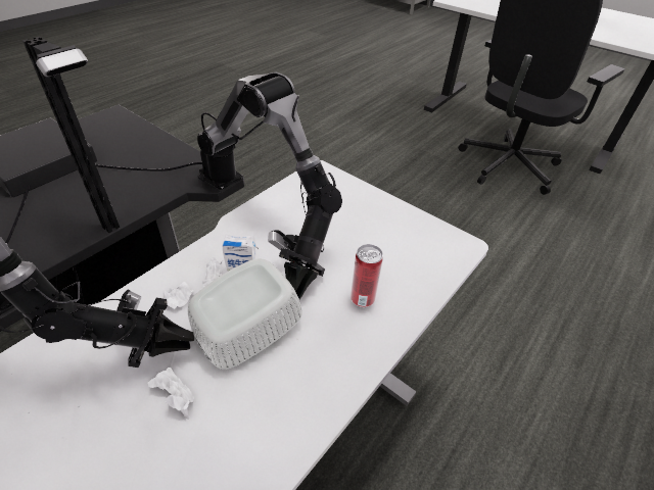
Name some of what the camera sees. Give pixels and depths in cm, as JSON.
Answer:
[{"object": "red soda can", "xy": [369, 284], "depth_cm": 89.7}, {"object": "crumpled white tissue", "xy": [175, 301], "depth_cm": 93.4}, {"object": "green basket", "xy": [241, 308], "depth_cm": 80.2}]

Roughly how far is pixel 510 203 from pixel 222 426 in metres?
2.19

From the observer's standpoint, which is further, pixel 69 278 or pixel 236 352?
pixel 69 278

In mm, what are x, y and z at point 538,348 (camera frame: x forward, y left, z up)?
(1785, -870, -428)

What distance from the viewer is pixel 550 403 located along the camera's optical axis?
1613 mm

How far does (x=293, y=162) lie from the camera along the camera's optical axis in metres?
2.69

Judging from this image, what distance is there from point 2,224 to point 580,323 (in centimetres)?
211.5

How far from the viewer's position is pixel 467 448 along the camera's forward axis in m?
1.48

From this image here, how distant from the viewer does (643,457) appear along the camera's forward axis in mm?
1485

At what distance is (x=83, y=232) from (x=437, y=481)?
4.242ft

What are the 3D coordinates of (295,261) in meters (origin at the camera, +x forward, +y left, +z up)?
(0.912, 0.066, -0.036)

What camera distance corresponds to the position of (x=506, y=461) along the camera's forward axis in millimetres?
1456

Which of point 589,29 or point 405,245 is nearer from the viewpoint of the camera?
point 405,245

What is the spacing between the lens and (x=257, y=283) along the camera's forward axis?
0.83 meters

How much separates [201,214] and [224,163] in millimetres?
1207

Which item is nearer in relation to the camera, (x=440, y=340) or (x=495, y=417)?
(x=495, y=417)

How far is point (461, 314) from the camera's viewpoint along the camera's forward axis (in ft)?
6.21

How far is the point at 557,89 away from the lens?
2118 mm
